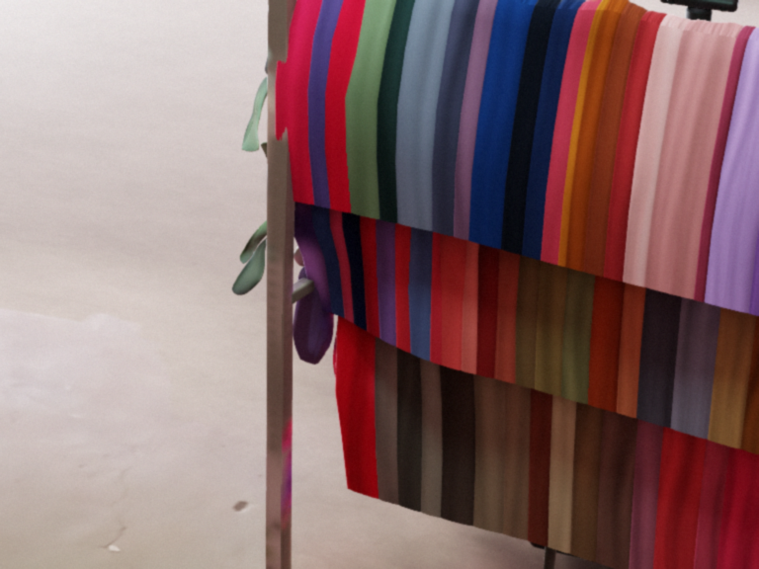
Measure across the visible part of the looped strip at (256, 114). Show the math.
True span ≈ 15.1 cm
Edge pixels: (249, 152), (264, 78)
Span in pixels = √((264 - 249)² + (152 - 78)²) = 76 px
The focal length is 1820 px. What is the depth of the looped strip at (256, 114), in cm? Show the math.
Distance from the camera = focal length × true span / span in pixels = 1820 × 15.1 / 76 = 361.6 cm
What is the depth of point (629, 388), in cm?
348.2
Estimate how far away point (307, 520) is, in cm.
475.0
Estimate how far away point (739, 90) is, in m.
3.11
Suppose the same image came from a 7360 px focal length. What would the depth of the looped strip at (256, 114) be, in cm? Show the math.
Distance from the camera = focal length × true span / span in pixels = 7360 × 15.1 / 76 = 1462.3 cm
